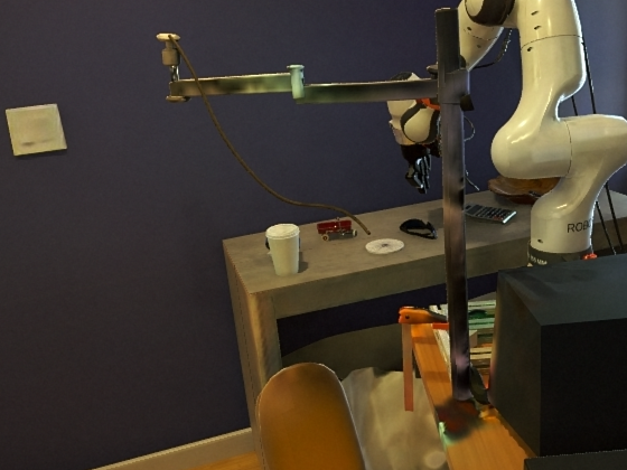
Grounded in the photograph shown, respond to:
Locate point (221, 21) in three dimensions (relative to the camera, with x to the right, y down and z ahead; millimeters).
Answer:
(-256, -590, 1894)

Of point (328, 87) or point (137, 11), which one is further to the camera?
point (137, 11)

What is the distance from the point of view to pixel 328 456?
0.818m

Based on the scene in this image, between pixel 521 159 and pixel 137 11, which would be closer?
pixel 521 159

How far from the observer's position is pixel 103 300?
6.615 ft

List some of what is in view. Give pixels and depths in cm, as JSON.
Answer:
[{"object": "white round disc", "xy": [374, 246], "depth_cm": 186.9}, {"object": "red toy", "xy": [338, 225], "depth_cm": 200.1}, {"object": "grey calculator", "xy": [470, 214], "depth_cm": 201.1}, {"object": "black sunglasses", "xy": [411, 224], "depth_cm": 198.7}]

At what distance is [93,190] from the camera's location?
1.918 meters

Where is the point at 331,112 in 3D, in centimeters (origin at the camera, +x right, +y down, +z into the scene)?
(5.6, -37.0, 206.7)

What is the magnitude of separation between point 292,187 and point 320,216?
0.444ft

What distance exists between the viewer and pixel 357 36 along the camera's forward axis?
2025 mm

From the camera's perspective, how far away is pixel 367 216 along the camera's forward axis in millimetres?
2151

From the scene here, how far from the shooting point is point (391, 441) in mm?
1889

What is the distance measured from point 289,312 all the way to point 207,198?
0.501 meters

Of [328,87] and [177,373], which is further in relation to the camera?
[177,373]

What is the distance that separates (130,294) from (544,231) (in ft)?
4.074

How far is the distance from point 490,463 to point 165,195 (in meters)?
1.250

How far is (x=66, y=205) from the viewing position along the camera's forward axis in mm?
1907

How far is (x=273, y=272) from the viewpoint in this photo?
178.6 centimetres
